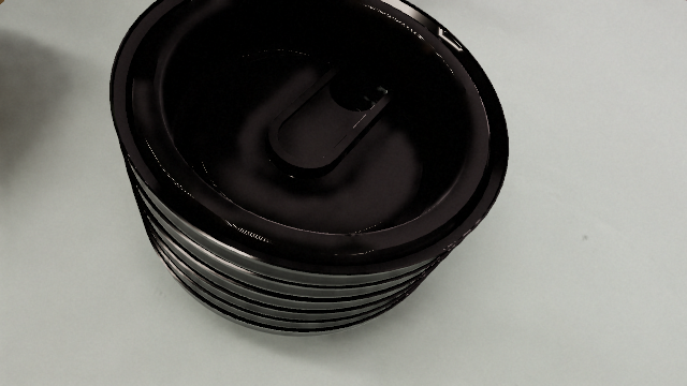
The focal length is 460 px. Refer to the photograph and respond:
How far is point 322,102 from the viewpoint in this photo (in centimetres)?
12.4

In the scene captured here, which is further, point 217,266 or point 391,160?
point 391,160

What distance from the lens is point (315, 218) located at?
0.108 meters

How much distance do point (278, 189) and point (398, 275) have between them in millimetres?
36

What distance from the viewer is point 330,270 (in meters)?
0.084

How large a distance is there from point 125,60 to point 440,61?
0.254 feet

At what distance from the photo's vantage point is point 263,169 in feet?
0.369

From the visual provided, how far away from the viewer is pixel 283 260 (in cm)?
8.4

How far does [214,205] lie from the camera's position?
0.279 ft

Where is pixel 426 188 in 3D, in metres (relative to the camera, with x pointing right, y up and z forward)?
(0.022, 0.001, 0.124)

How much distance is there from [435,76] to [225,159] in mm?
61

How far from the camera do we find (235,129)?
115 mm

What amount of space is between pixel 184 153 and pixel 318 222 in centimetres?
3.7

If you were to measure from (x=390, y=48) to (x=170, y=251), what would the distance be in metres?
0.082

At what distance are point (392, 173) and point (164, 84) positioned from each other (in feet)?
0.192

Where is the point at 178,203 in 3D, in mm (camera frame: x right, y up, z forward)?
(-32, -2, 89)

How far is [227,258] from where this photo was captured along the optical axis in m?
0.086

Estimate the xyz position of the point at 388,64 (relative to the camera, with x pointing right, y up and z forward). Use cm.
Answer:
(1.3, 3.8, 13.8)

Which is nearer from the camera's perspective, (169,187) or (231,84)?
(169,187)

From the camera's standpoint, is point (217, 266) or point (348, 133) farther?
point (348, 133)

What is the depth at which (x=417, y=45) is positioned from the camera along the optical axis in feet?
0.419
